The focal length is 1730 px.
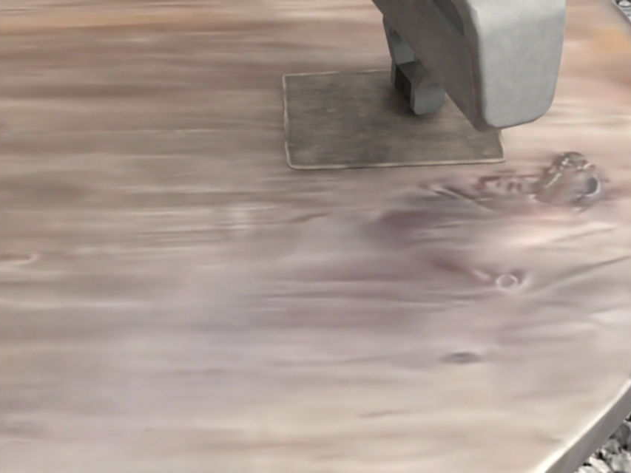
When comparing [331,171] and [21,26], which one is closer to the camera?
[331,171]

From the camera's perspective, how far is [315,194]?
2.839 ft

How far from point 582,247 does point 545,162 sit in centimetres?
6.4

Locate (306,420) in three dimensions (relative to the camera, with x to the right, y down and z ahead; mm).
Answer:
(-4, 81, 760)

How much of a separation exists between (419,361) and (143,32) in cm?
28.9

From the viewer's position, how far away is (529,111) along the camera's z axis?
81.1 cm

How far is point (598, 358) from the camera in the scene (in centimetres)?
78.5

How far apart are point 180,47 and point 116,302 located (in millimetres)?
199

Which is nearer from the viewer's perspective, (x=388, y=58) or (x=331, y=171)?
(x=331, y=171)

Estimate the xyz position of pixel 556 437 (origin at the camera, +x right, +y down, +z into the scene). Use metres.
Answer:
(0.105, 0.087, 0.753)

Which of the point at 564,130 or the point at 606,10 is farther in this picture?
the point at 606,10

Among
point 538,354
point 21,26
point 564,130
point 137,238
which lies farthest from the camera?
point 21,26

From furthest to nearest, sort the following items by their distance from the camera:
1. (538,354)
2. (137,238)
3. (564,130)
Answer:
(564,130) > (137,238) > (538,354)

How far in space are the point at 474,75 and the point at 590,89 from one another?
0.151 meters

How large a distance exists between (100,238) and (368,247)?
13.0 centimetres

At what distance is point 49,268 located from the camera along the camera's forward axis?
0.829 m

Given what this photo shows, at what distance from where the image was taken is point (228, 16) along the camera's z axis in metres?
0.978

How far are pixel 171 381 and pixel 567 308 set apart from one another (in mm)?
187

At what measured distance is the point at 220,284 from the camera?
82.0cm

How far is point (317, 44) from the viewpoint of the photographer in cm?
95.7

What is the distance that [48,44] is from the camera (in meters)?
0.960

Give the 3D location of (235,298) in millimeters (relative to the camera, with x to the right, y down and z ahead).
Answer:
(-38, 29, 814)

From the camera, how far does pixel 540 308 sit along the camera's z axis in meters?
0.807
